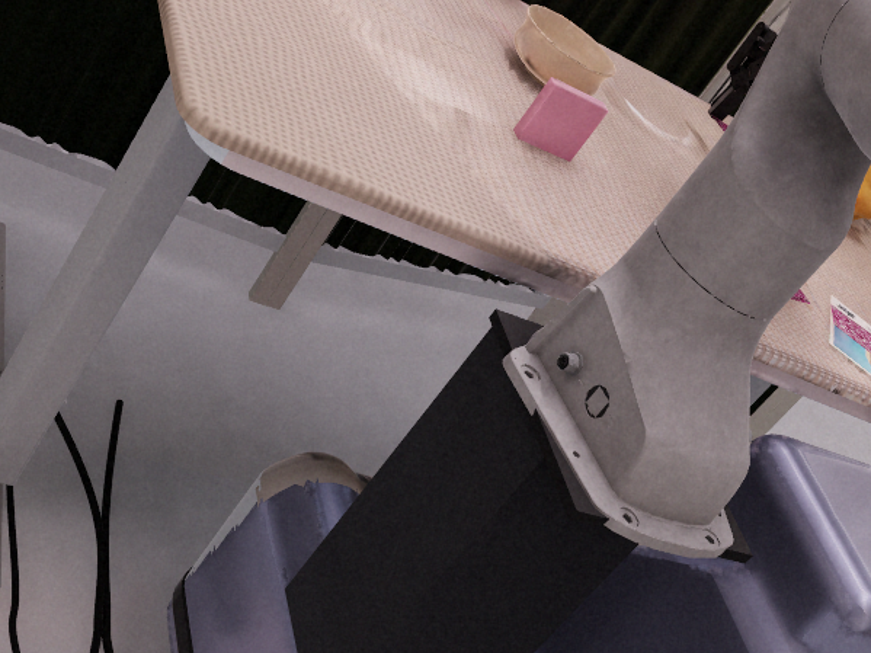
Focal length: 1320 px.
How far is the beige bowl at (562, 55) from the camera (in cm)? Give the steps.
Actual span ≈ 10.8 cm
Edges: (520, 26), (600, 86)
Span in the image = √((600 − 520)² + (86 − 26)²) = 100 px
Distance = focal length × actual span / span in the image = 1320 × 10.8 / 100 = 142.6 cm
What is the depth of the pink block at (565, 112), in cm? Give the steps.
Actual span ≈ 6.8 cm
Edges: (540, 148), (581, 91)
Span in the image = √((581 − 540)² + (148 − 91)²) = 70 px
Distance = focal length × actual span / span in the image = 1320 × 6.8 / 70 = 128.2 cm
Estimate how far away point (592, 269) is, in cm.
118.1
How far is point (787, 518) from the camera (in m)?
1.048
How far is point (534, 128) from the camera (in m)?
1.294
